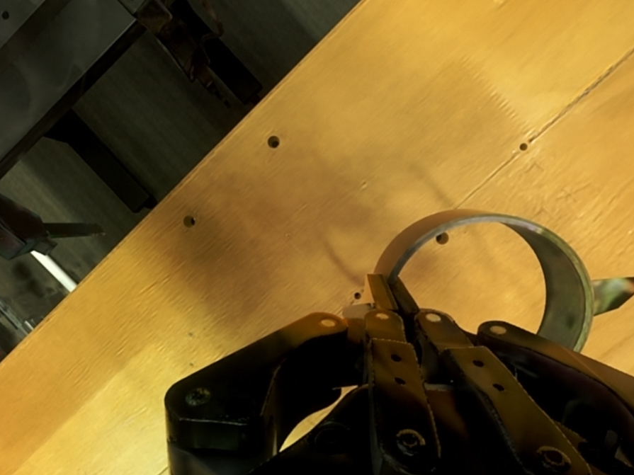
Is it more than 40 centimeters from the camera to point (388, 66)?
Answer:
no
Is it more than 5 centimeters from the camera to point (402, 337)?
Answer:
yes
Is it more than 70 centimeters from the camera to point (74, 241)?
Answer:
yes
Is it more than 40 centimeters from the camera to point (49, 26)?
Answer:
no
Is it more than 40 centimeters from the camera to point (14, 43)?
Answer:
no
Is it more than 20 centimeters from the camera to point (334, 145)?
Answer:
yes
